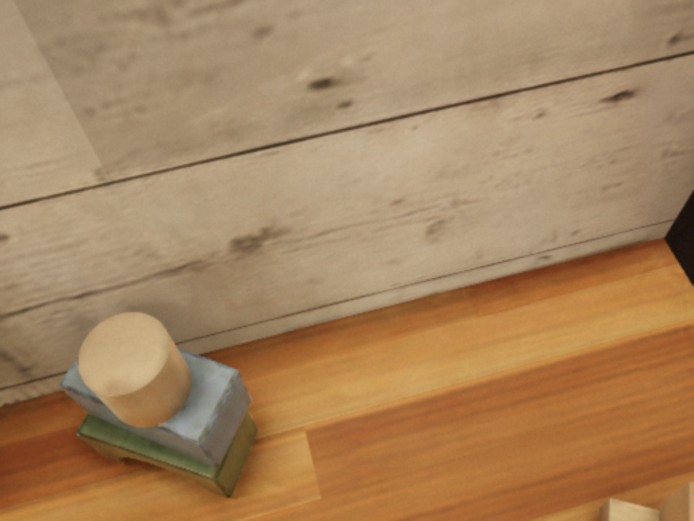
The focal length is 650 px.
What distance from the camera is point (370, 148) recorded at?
0.714 feet

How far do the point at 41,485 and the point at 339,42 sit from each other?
0.219 m

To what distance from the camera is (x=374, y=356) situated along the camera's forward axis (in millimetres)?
296

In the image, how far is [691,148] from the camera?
0.266 metres

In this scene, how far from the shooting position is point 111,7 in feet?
0.507

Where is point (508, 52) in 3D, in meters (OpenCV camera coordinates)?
(0.050, -0.064, 0.199)

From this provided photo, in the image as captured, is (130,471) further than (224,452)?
Yes

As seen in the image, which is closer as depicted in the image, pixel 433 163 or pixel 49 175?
pixel 49 175

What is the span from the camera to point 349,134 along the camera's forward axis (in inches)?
8.26

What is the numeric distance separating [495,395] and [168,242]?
0.502 feet

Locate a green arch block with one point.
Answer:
(224, 483)

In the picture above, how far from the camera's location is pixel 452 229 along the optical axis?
271 mm

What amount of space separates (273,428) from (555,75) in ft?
0.588

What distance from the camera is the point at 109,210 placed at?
0.210m

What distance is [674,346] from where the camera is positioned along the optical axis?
29.1cm

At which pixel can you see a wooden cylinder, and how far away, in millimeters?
(134, 357), 203 millimeters

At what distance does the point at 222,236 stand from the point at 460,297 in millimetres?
127

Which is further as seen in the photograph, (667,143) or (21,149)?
(667,143)

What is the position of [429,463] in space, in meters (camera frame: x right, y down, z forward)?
(0.034, 0.084, 0.268)
